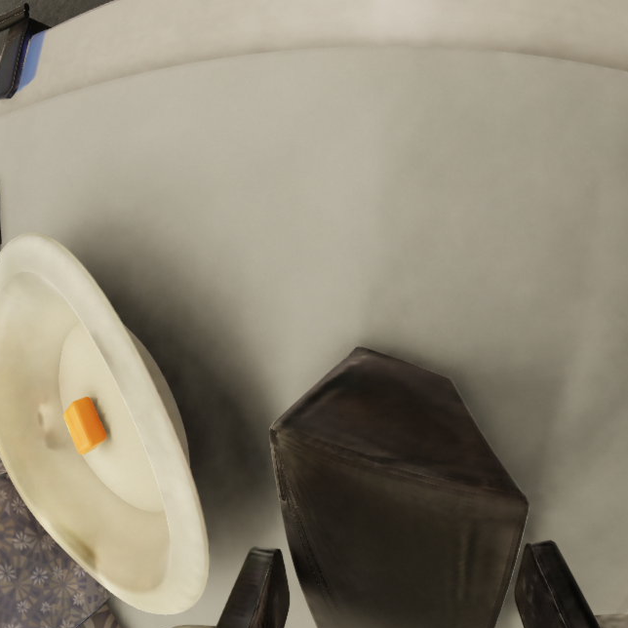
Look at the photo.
1. For this image, determine the depth of the black box seen at x=416, y=566.
62 mm.
2. For this image, determine the depth of the small orange block seen at x=84, y=440.
158 mm.
3. For this image, determine the depth of pixel x=254, y=345.
131 mm.
4. For this image, determine the depth of the cream bowl seen at x=22, y=321.
156 mm.
5. For this image, determine the depth of pixel x=200, y=120.
126 mm.
